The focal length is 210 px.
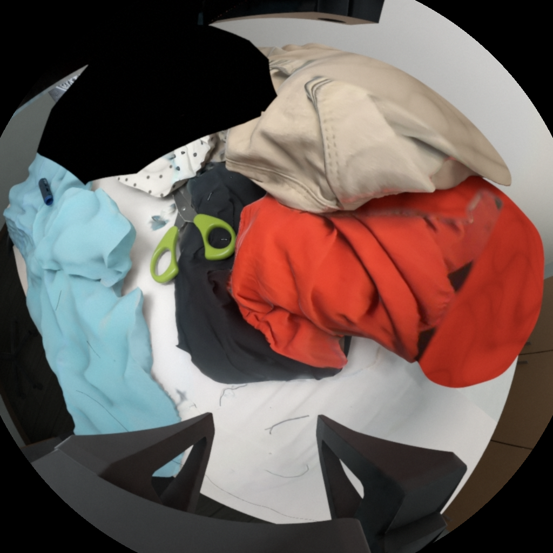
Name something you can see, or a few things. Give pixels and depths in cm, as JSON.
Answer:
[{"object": "red garment", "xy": [454, 286], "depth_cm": 9.5}, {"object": "beige garment", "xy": [336, 153], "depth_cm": 7.7}, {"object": "green handled scissors", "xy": [200, 220], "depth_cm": 21.9}]

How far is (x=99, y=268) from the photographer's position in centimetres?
17.0

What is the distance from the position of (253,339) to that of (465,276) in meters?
0.168

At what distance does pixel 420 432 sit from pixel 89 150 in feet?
1.119

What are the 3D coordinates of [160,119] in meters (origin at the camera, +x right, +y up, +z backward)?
(-0.010, 0.014, -0.013)

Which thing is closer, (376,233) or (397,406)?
(376,233)

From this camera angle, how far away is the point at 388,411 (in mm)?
190

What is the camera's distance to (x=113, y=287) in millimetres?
188

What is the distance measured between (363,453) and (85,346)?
0.944 ft

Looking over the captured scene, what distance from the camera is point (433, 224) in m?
0.093

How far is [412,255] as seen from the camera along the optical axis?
97 mm

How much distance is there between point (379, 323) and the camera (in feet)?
0.392

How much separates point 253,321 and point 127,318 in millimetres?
126

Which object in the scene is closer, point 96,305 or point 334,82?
point 334,82

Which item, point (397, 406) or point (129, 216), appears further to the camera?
point (129, 216)

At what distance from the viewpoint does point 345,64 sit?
7.8cm

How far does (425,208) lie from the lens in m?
0.094

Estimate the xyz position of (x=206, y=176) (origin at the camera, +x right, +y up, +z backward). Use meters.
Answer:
(-0.086, 0.122, -0.232)
